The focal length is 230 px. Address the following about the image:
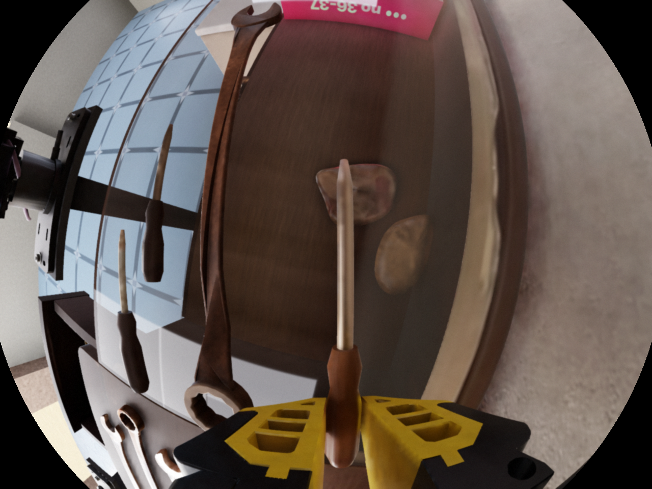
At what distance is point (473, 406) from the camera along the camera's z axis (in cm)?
12.1

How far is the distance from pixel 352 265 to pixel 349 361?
0.034 metres

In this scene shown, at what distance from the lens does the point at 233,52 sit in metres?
0.122

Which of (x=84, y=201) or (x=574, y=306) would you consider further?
(x=84, y=201)

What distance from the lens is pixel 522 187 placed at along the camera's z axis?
12.6 centimetres

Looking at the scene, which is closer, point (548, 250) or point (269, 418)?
point (269, 418)

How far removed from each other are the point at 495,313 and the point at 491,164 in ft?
0.334

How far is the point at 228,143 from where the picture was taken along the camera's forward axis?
121 mm

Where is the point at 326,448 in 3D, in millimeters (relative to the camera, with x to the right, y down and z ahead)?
(0, 89, 75)

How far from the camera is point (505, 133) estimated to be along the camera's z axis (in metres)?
0.128

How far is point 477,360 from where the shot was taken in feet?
0.403

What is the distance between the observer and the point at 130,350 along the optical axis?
115 millimetres

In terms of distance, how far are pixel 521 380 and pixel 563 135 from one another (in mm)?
212

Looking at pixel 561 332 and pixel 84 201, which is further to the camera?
pixel 84 201

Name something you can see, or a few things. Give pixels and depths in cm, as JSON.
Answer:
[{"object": "long rusty spanner", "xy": [217, 317], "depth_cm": 12.1}, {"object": "dark screwdriver", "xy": [133, 364], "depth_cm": 11.4}]

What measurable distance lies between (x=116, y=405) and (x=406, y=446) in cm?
28.0

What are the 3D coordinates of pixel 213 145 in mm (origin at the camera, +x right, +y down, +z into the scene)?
(-67, -59, 121)

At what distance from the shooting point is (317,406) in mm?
67
